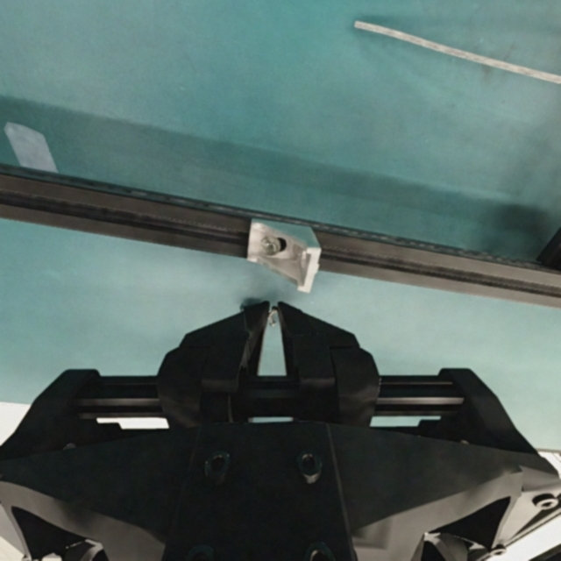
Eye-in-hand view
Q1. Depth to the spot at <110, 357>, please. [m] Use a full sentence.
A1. The spot at <110, 357> lies at roughly 0.194 meters from the camera.

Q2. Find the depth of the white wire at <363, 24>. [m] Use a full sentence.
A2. Looking through the camera, the white wire at <363, 24> is about 0.103 meters away.

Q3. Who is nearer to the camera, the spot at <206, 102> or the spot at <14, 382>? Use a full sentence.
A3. Looking at the spot at <206, 102> and the spot at <14, 382>, the camera sits closer to the spot at <206, 102>.

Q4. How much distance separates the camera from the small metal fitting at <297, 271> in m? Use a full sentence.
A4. The small metal fitting at <297, 271> appears at a camera distance of 0.105 meters.

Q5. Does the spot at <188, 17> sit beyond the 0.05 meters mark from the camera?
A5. Yep

